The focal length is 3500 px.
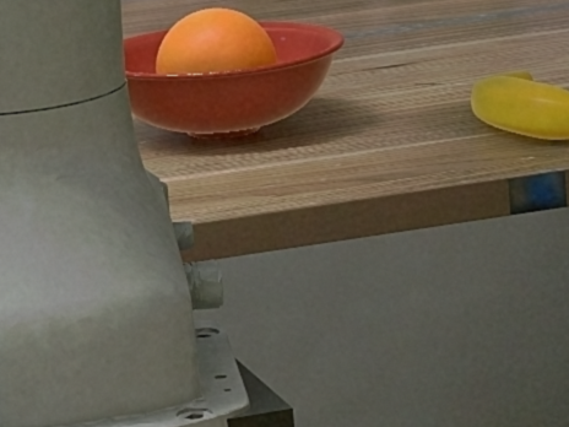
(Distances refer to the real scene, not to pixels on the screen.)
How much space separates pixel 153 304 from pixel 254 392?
0.07m

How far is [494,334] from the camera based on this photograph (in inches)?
147.77

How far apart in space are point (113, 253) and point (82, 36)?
106 mm

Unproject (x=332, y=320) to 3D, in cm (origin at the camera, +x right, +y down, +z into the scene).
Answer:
(5.1, 11.3, 369.7)

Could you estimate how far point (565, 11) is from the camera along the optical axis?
256.4cm

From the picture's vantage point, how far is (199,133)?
222.8 centimetres

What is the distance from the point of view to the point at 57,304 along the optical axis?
157.5 centimetres

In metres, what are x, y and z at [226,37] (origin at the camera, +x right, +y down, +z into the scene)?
(-0.037, -0.112, 2.221)

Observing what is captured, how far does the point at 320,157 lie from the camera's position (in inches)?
85.26

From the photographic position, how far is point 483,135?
86.19 inches

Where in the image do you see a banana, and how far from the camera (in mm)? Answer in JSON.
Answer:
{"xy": [507, 92], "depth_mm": 2164}

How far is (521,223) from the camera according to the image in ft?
12.26

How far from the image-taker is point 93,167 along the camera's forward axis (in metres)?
1.63
